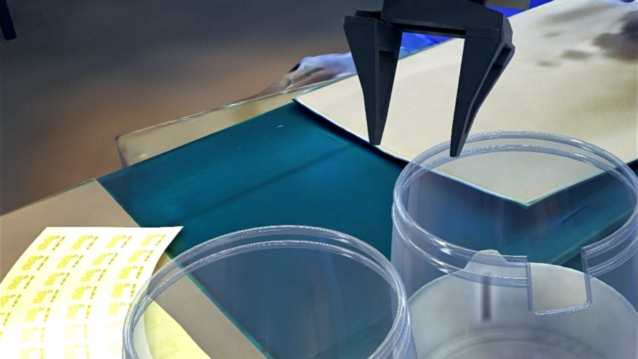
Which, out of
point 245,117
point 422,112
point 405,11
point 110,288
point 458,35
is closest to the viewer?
point 405,11

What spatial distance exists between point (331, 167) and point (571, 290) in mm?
346

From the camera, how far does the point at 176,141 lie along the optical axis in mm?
1204

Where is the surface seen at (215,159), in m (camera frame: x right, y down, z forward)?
(-0.114, -0.022, 0.950)

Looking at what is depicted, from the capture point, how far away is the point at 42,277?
779mm

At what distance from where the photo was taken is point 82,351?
2.215 feet

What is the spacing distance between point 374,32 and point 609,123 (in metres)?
0.507

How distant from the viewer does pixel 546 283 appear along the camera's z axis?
632 mm

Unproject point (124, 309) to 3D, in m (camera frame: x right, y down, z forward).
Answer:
(-0.161, 0.107, 0.716)

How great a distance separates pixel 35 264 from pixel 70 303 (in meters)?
0.092

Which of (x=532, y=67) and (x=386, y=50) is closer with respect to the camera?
(x=386, y=50)

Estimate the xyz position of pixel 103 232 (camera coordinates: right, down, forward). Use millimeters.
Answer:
(-208, 51, 835)

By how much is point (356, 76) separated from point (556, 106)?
0.251 meters

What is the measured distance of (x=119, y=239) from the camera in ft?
2.699

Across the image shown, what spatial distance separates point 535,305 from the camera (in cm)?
64.6

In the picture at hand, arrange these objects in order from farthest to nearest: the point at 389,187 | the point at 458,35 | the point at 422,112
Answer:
the point at 422,112, the point at 389,187, the point at 458,35

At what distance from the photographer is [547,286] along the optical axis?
2.076 feet

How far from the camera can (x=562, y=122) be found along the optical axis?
933 mm

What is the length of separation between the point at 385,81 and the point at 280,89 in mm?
1272

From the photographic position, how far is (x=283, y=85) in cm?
181.4

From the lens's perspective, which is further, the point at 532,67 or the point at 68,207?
the point at 532,67

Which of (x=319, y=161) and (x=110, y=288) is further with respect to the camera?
(x=319, y=161)

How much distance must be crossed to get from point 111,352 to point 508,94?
0.559m
